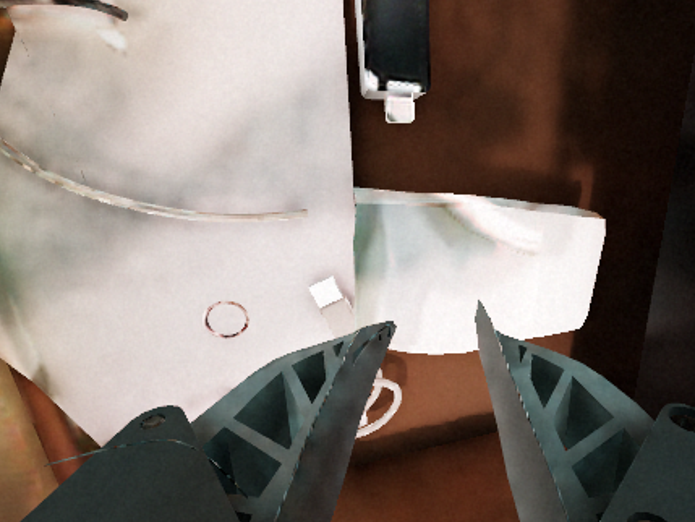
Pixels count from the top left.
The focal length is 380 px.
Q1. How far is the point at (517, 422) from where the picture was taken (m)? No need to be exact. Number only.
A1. 0.07

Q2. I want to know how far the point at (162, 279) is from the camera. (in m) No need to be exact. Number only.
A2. 0.20

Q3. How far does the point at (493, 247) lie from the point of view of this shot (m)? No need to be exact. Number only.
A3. 0.15

